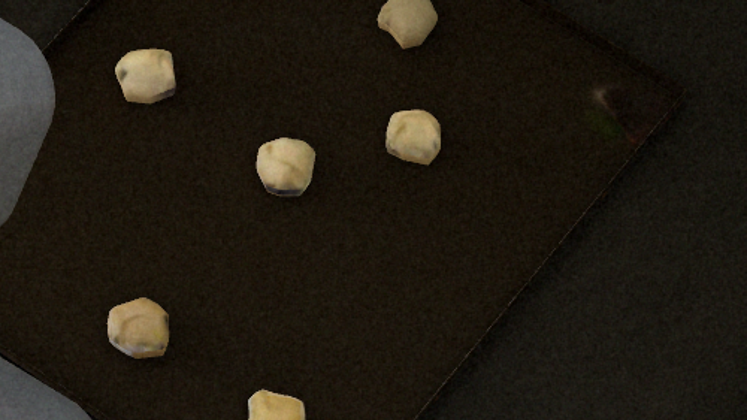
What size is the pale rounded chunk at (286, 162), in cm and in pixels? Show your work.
Real size ≈ 4.1 cm
Edges: (286, 137), (286, 195)
Apparent size = 195 - 137 = 58 px
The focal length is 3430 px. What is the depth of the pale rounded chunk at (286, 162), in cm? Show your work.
Depth = focal length * real size / apparent size = 3430 * 4.1 / 58 = 242.5 cm
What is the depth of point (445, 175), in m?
2.402
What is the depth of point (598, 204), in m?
2.391
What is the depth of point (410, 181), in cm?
239.9
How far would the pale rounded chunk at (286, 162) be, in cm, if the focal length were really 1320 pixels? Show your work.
Depth = focal length * real size / apparent size = 1320 * 4.1 / 58 = 93.3 cm
